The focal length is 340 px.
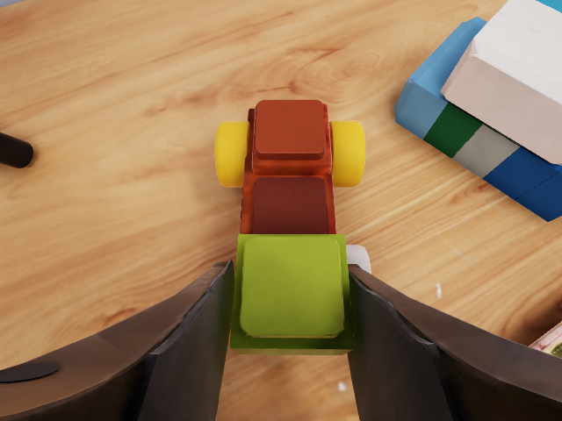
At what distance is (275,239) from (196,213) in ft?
0.304

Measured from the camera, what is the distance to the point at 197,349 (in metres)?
0.066

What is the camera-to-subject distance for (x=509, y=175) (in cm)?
17.1

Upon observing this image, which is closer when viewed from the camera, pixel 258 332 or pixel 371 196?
pixel 258 332

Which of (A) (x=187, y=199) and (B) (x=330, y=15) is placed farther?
(B) (x=330, y=15)

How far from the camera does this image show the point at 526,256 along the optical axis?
0.556 ft

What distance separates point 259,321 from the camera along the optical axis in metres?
0.085

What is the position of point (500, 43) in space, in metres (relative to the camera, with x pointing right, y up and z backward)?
(0.089, 0.068, -0.137)

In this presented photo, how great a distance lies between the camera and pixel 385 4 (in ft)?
0.782

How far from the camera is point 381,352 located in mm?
72

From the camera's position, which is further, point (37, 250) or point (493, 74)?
point (37, 250)

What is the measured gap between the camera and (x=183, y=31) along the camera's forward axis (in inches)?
8.93

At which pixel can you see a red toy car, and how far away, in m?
(287, 222), 0.117 m

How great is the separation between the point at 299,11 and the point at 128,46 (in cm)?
11.8

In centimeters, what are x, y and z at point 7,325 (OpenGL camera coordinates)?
(-12.6, -5.3, -15.5)

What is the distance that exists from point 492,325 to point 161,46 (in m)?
0.248

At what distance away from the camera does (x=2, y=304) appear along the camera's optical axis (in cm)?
15.8

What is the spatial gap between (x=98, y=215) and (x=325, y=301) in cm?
14.0
